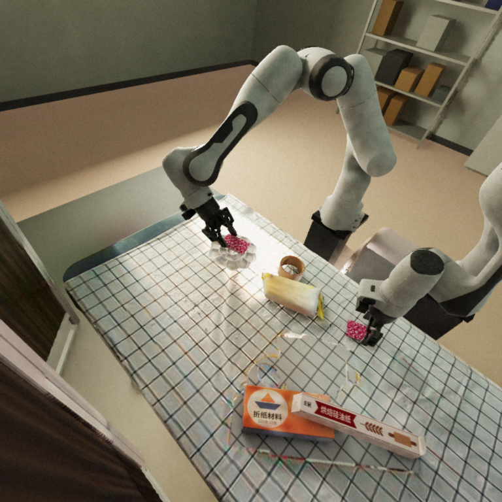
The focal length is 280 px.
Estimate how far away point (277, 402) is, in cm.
67.6
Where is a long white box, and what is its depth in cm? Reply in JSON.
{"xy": [368, 425], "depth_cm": 65.1}
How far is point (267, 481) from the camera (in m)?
0.61
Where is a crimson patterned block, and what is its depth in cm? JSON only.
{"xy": [234, 244], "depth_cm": 99.6}
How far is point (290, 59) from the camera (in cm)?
70.4
